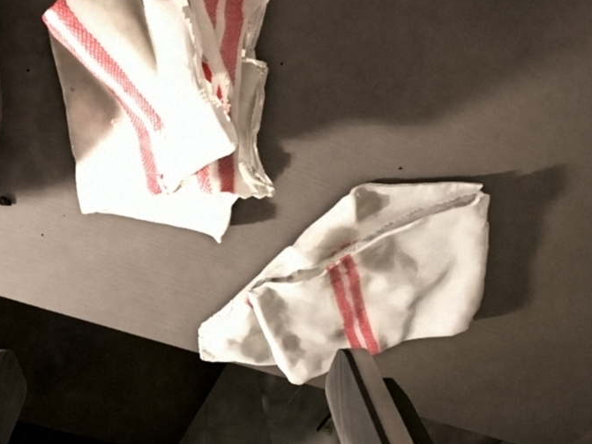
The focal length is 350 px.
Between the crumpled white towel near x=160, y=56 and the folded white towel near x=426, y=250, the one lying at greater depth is the folded white towel.
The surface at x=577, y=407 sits 54.2 cm from the camera.
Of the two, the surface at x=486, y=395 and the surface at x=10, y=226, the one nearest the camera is the surface at x=10, y=226.
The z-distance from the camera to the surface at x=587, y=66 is 32.4 cm.
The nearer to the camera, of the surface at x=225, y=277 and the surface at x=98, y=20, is the surface at x=98, y=20.
